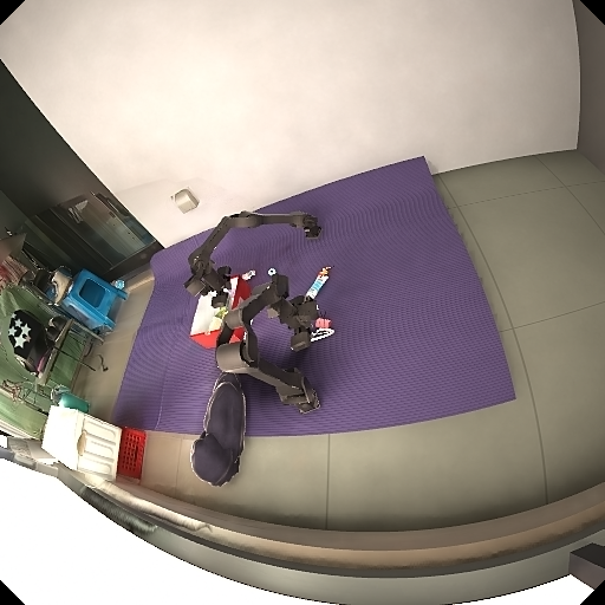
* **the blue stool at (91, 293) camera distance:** 1.642 m
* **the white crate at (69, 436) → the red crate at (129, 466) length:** 0.301 m
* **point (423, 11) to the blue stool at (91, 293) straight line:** 2.467 m
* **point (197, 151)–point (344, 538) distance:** 1.543 m
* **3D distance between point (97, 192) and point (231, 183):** 1.054 m
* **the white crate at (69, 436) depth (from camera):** 0.716 m
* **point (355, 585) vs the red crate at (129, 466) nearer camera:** point (355, 585)
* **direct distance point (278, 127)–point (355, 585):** 1.481 m
